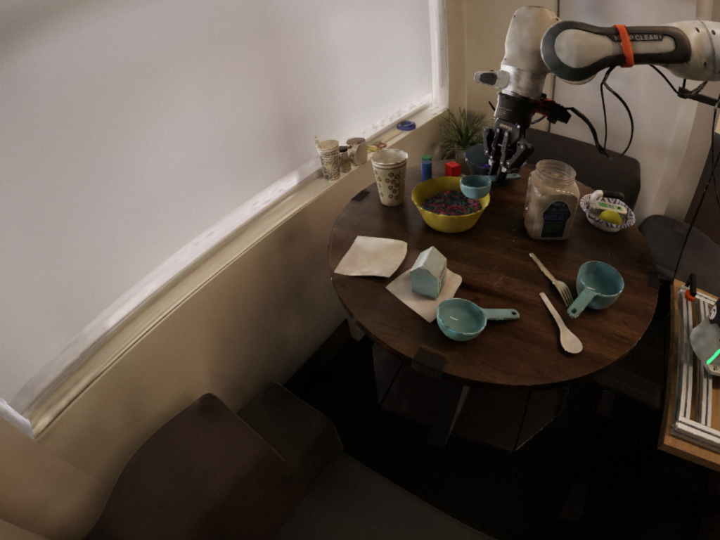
| the small teal measuring cup at (478, 183) distance from lens | 69.1cm |
| more distant: the white napkin at (382, 256) or the medium teal measuring cup at (464, 313) | the white napkin |
| depth reading for the green plant at (463, 143) | 194.6cm |
| Euclidean pixel (335, 407)–the yellow bowl at (436, 224) | 117.4cm |
| closer to viewer the large teal measuring cup at (598, 276) vs pixel (335, 407) | the large teal measuring cup at (598, 276) |
| range to the large jar at (541, 215) | 67.8cm |
